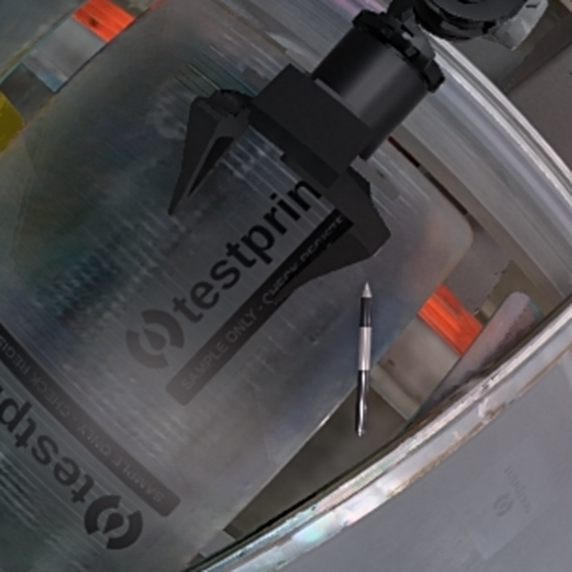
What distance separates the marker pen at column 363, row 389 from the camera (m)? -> 0.403m
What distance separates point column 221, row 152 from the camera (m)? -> 0.283m
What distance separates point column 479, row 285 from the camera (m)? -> 1.003m
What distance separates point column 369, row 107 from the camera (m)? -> 0.224m
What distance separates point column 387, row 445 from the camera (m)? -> 0.406m
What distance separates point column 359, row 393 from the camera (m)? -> 0.404m
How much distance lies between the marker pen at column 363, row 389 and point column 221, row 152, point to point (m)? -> 0.240m
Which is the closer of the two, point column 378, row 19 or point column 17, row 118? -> point column 378, row 19
